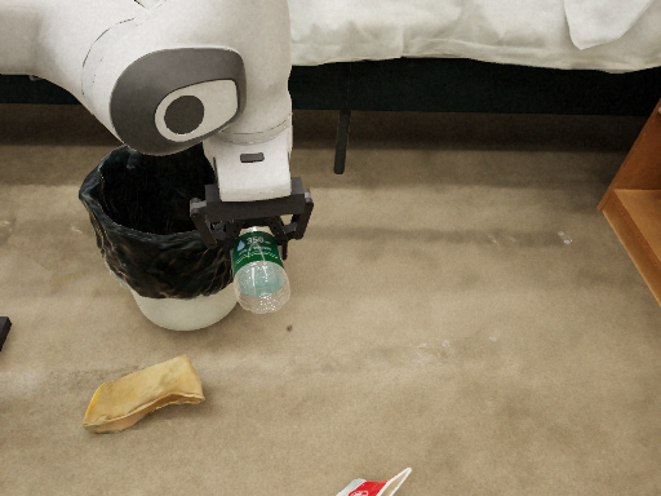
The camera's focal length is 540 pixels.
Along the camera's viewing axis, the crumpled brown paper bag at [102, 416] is 818 mm out.
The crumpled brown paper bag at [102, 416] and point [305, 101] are 725 mm apart.
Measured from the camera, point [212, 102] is 414 mm away.
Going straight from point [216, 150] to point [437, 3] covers 679 mm.
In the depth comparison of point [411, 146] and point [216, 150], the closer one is point [216, 150].
